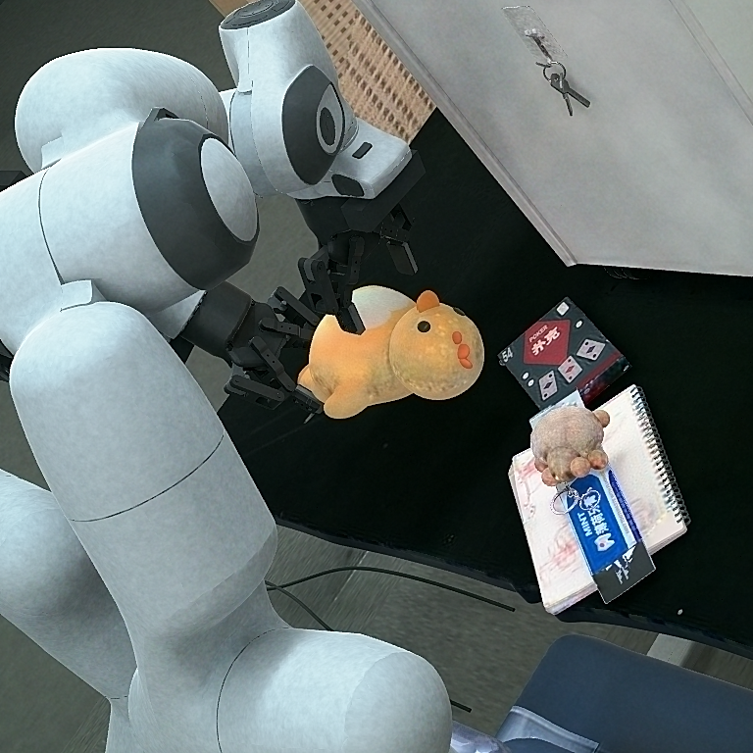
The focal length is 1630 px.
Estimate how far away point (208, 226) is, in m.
0.961
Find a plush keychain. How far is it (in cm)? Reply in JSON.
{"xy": [580, 436], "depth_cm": 146.9}
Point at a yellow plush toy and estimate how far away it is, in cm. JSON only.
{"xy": [402, 365], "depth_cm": 160.1}
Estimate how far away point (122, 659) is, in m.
1.502
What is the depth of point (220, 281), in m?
1.002
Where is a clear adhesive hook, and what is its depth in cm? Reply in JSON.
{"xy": [543, 45], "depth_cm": 138.1}
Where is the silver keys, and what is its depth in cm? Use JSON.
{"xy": [561, 80], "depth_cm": 138.9}
